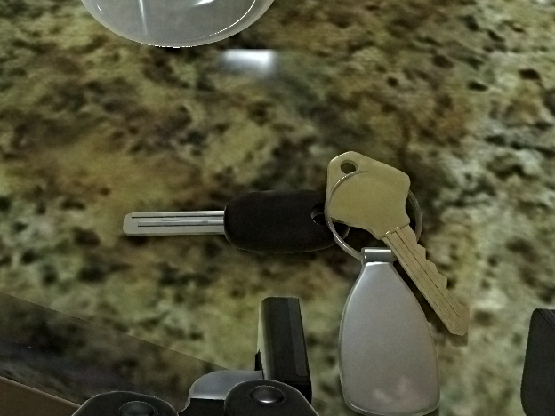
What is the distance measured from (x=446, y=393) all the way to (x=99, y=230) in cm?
10.0

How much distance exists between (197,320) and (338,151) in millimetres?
68

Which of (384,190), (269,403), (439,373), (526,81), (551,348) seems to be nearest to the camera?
(269,403)

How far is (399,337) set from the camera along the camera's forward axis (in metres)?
0.21

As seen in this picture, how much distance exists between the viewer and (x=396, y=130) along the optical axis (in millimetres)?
254

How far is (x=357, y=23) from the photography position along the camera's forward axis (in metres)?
0.28

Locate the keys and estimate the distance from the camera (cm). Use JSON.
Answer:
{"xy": [387, 332], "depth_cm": 21.2}

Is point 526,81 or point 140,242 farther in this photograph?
point 526,81

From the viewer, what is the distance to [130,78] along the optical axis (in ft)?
0.86

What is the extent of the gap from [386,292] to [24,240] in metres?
0.10

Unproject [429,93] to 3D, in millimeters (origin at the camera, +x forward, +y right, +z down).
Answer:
(263, 47, -35)

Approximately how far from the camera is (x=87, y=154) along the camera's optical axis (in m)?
0.24

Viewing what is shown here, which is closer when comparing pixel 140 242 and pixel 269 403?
pixel 269 403

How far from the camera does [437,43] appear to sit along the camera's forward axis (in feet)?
0.90

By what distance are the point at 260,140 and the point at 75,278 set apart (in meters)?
0.07

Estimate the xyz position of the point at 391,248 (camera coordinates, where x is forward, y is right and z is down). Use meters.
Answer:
(0.224, 0.030, 0.011)

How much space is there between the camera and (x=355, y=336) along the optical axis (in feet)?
0.69

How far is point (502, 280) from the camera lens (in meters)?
0.23
